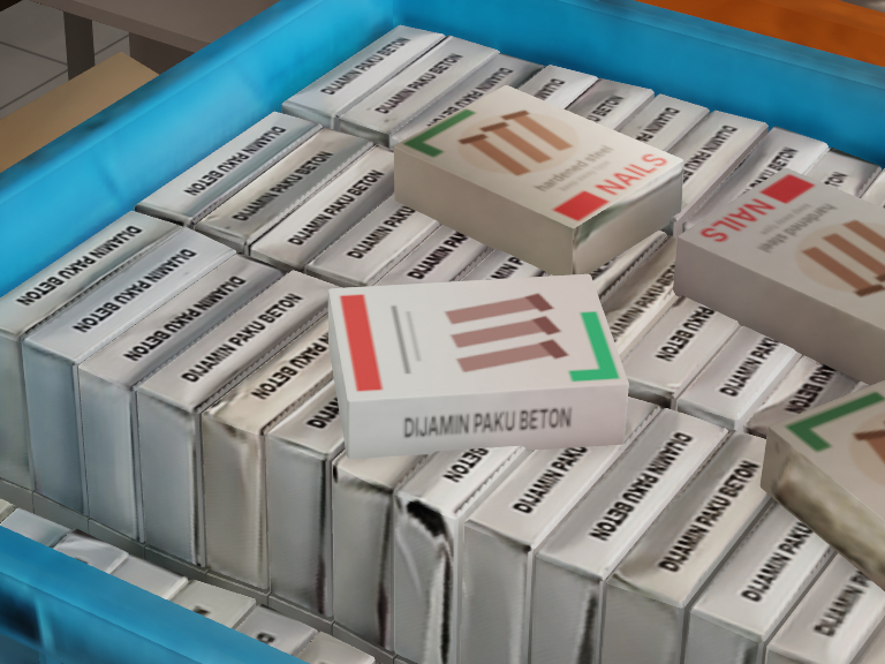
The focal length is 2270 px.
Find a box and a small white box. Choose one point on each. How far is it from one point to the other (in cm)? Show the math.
Box: at (546, 167), depth ≈ 84.7 cm
Small white box: at (573, 376), depth ≈ 73.5 cm
Gap in the image plane ≈ 7.6 cm
Depth gap = 84.7 - 73.5 = 11.2 cm
Straight-line distance = √(gap in the image plane² + depth gap²) = √(7.6² + 11.2²) = 13.5 cm
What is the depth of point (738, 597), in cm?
68.2
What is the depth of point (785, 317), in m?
0.79
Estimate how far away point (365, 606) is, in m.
0.76
